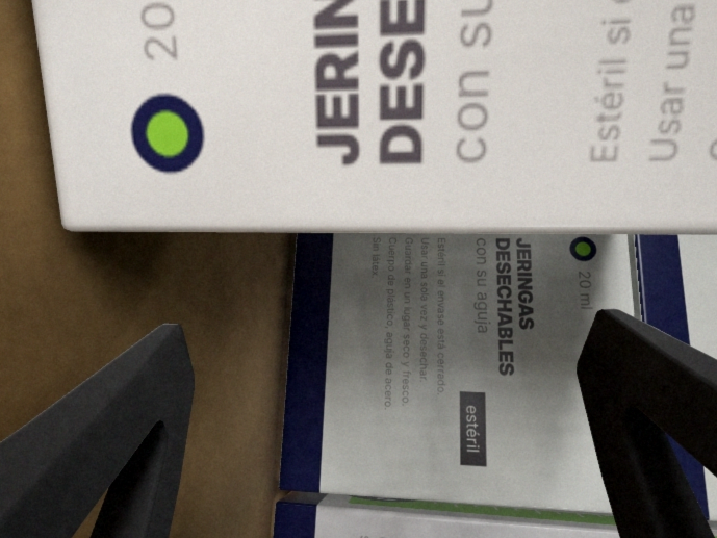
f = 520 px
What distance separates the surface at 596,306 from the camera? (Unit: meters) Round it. 0.27 meters.
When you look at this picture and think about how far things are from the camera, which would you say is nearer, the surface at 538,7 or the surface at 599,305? The surface at 538,7.
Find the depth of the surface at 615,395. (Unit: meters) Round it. 0.08 meters.
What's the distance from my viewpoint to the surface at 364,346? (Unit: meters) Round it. 0.28 meters.
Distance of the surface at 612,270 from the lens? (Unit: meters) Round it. 0.28 meters.
